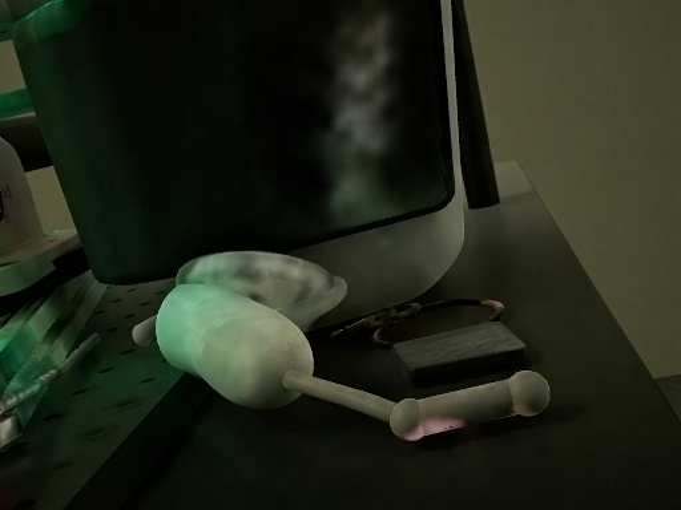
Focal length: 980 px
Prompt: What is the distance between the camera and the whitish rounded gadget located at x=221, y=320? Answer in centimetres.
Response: I'd say 30.6 cm.

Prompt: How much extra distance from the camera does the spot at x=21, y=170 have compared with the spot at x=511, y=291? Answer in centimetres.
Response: My estimate is 9.5 cm.

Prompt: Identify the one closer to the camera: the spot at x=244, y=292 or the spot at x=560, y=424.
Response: I'd say the spot at x=560, y=424.

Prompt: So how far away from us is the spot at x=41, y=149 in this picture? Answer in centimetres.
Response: The camera is 59.4 cm from the spot at x=41, y=149.

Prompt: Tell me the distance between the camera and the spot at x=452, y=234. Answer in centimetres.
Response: 41.9 cm, roughly.

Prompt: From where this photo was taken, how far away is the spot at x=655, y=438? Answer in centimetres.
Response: Depth: 23.6 cm.

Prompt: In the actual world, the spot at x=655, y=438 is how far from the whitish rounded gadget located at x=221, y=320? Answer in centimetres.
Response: My estimate is 13.4 cm.

